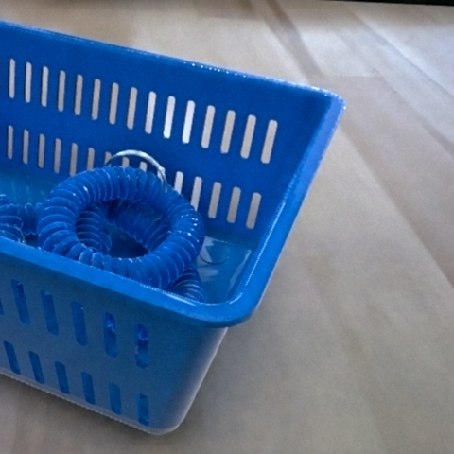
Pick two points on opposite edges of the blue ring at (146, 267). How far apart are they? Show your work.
Actual size: about 4.8 cm
Edges: (54, 188), (205, 239)
Size in pixels = sqrt((205 - 54)^2 + (239 - 188)^2) = 159 px
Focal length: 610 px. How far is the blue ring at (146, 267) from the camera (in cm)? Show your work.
Depth = focal length * actual size / size in pixels = 610 * 4.8 / 159 = 18.4 cm
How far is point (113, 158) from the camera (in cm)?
20.4
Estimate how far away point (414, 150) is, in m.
0.294
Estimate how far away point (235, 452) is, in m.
0.152
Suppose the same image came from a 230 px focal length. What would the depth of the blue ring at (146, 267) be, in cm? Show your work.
Depth = focal length * actual size / size in pixels = 230 * 4.8 / 159 = 6.9 cm
